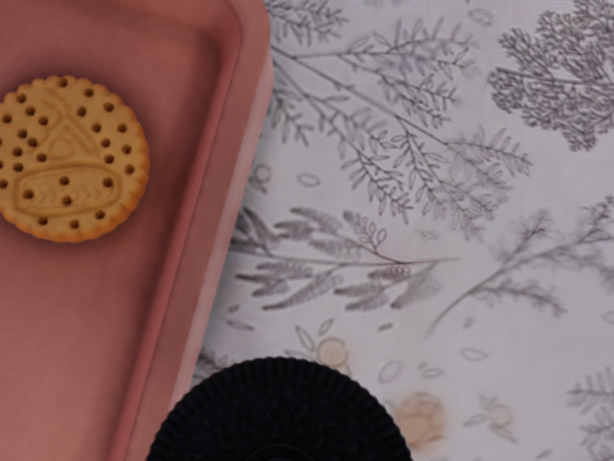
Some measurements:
Estimate depth: point (215, 19).
[A] 2 inches
[B] 8 inches
[C] 16 inches
[D] 3 inches
Answer: [B]
How far is point (495, 45) from me, looking through this camera?
[A] 3 inches
[B] 6 inches
[C] 16 inches
[D] 9 inches
Answer: [D]
Between point (495, 45) and the tan round cookie at (45, 153), what's the distance?
[A] 3 inches
[B] 6 inches
Answer: [B]
How far is point (523, 18) located from point (205, 202)?
[A] 26 inches
[B] 16 inches
[C] 6 inches
[D] 9 inches
Answer: [C]
